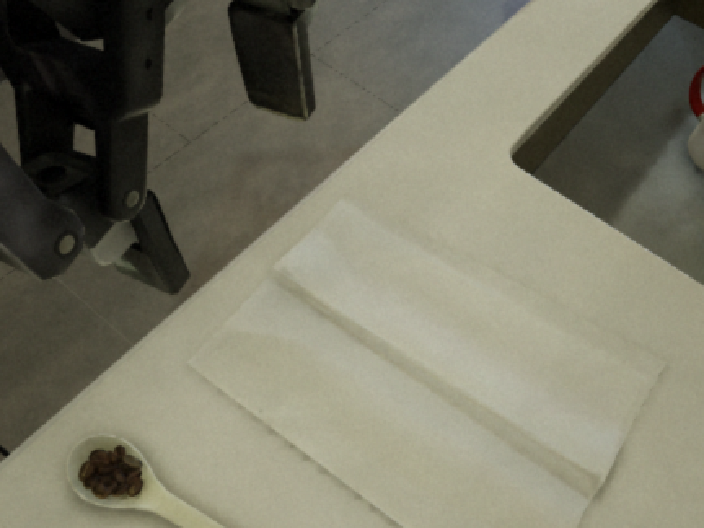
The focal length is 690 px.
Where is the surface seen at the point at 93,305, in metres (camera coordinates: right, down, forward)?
(-0.525, 0.084, 1.367)

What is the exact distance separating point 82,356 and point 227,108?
2.415ft

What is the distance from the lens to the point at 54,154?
5.70 inches

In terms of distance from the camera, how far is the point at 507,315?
0.468 m

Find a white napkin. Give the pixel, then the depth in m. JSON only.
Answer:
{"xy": [326, 352], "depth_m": 0.433}

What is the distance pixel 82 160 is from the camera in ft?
0.475

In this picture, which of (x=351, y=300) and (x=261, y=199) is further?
(x=261, y=199)

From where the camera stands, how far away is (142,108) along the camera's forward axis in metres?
0.132

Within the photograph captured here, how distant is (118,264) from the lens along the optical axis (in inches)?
7.17

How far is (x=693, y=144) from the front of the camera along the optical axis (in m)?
0.826

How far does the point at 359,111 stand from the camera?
178.4cm

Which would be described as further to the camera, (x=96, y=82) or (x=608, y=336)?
(x=608, y=336)

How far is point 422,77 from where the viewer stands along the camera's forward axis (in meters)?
1.892

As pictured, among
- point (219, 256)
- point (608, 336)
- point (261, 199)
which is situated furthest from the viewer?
point (261, 199)

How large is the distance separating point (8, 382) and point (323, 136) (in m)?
0.913

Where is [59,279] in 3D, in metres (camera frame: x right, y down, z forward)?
(-0.604, 0.032, 1.387)

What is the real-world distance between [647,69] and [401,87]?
39.55 inches

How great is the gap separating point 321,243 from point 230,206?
1114 mm
